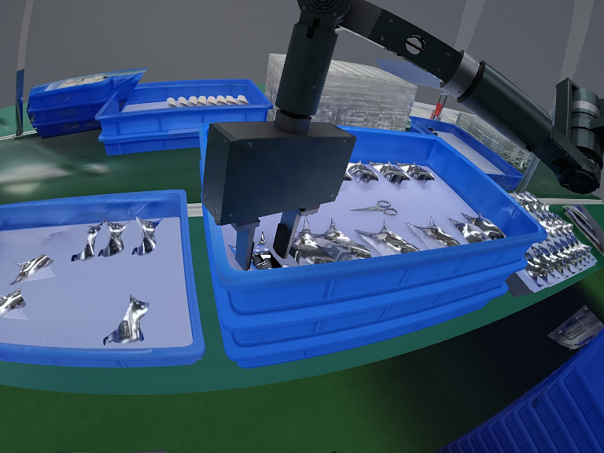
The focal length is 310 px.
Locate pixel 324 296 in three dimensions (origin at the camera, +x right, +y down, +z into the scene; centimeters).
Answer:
(2.5, 7.8, 33.5)

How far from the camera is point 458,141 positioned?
4.496ft

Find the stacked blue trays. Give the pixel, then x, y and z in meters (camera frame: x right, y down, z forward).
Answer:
(160, 139), at (-0.441, -0.270, 0.855)

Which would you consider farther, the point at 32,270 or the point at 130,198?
the point at 130,198

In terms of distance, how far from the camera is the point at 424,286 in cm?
39.1

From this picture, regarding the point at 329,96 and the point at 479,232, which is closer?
the point at 479,232

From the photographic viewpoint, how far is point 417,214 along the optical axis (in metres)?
0.54

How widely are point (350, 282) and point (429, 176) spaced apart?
15.75 inches

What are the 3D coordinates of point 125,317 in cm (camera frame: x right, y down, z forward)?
(-26.7, 13.8, 39.7)

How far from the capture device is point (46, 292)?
0.41 metres

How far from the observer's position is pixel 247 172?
25.4 centimetres

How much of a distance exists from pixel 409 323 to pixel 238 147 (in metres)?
0.36

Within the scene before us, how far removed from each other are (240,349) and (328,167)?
0.798ft

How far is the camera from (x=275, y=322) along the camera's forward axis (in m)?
0.32

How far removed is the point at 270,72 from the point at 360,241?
2.645ft

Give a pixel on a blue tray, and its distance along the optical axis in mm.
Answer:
(117, 211), 581 mm

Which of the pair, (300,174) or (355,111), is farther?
(355,111)

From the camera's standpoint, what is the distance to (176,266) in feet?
1.72

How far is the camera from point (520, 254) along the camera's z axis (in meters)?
0.46
